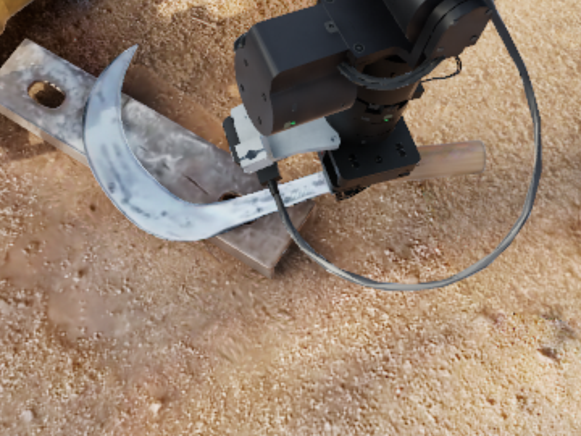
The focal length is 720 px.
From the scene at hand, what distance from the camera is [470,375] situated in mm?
637

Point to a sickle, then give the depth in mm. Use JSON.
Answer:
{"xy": [104, 100], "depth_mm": 697}

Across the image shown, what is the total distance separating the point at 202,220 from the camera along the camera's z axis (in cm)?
65.3

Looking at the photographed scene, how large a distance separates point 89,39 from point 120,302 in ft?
0.956

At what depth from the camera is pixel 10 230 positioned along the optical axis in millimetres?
695

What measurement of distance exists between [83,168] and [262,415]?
0.301 m

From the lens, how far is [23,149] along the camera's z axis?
0.726 metres

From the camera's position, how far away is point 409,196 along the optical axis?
697 mm

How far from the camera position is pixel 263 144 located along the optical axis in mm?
505

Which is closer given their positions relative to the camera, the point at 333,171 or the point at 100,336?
the point at 333,171

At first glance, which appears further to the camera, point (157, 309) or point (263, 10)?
point (263, 10)

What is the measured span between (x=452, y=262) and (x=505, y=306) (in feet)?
0.199

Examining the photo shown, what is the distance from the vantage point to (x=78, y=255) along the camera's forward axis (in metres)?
0.687

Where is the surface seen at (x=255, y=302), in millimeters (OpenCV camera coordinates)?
(-32, 78, 665)

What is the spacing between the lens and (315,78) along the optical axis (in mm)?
430

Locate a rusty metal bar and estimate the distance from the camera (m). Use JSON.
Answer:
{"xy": [158, 136], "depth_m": 0.686}

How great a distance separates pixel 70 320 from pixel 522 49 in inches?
20.48

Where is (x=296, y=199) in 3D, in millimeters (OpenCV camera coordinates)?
(5, -17, 658)
